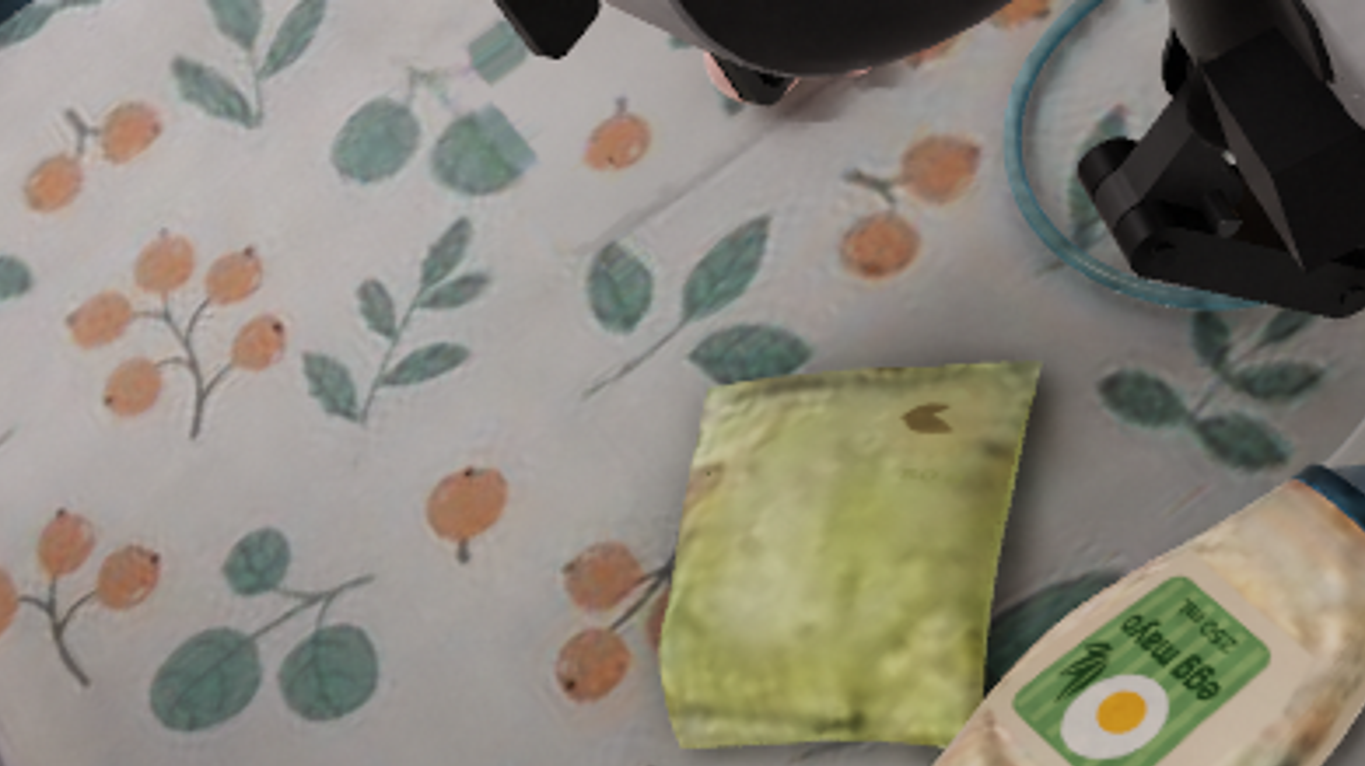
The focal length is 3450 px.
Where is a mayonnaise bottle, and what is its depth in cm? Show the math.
Position in the image: (1251, 610)
Endpoints: (1152, 560), (1326, 755)
Span in the image = sqrt((1326 - 1152)^2 + (755 - 560)^2) = 261 px
Real span ≈ 6.5 cm
Depth = focal length * real span / span in the image = 3450 * 6.5 / 261 = 85.9 cm
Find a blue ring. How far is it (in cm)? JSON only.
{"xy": [1058, 26], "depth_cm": 97.9}
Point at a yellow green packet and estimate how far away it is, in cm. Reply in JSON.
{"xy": [803, 487], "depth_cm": 92.0}
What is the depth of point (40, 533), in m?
1.04
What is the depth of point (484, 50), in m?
1.07
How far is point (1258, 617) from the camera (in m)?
0.82
